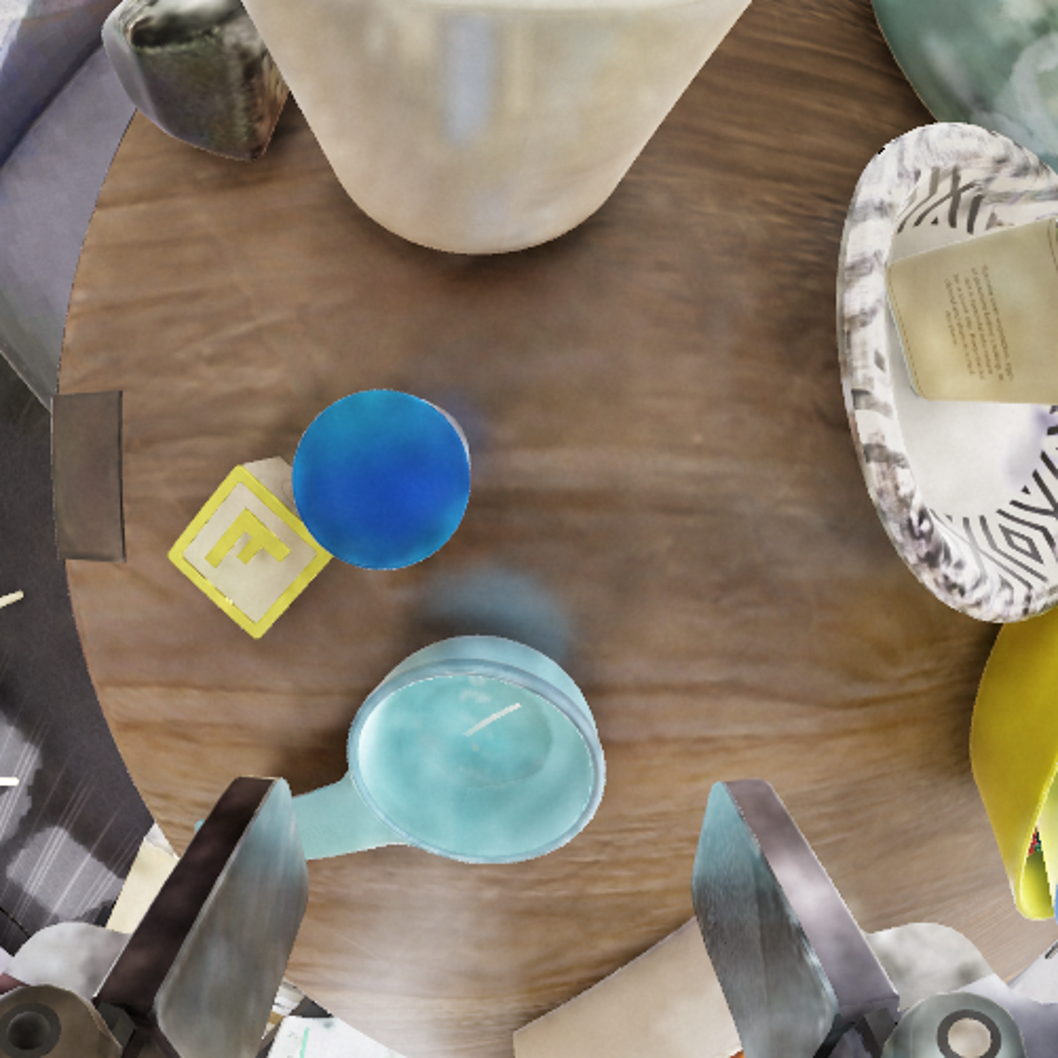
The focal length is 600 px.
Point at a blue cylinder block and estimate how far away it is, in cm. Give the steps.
Location: (385, 465)
Opposite edges: (291, 479), (470, 479)
Span in pixels = 470 − 291 = 179 px
Physical span ≈ 2.9 cm
Distance = focal length × physical span / span in pixels = 600 × 2.9 / 179 = 9.7 cm
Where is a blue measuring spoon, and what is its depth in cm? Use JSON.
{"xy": [480, 706], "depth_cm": 16.4}
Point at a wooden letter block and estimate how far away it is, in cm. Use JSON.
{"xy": [227, 550], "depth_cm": 12.2}
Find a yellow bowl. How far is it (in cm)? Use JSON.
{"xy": [1008, 714], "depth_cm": 14.8}
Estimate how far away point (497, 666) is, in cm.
12.5
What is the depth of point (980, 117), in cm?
11.5
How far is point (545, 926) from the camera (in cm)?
18.9
